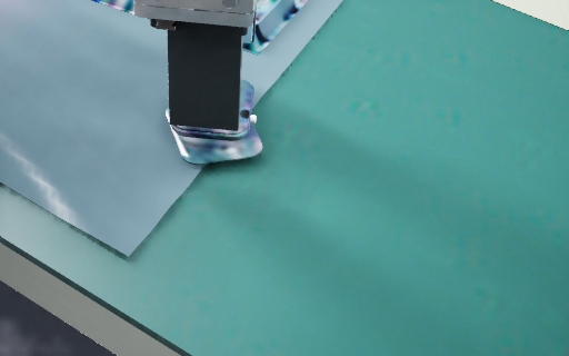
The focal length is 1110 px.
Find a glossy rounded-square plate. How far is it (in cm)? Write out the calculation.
Position in the image: (229, 152)
Opposite edges: (176, 144), (261, 144)
Apparent size = 261 - 176 = 85 px
Actual size ≈ 3.9 cm
Distance = focal length × actual size / apparent size = 1110 × 3.9 / 85 = 50.9 cm
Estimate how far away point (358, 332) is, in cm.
42.9
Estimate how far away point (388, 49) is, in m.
0.58
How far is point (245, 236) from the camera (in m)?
0.47
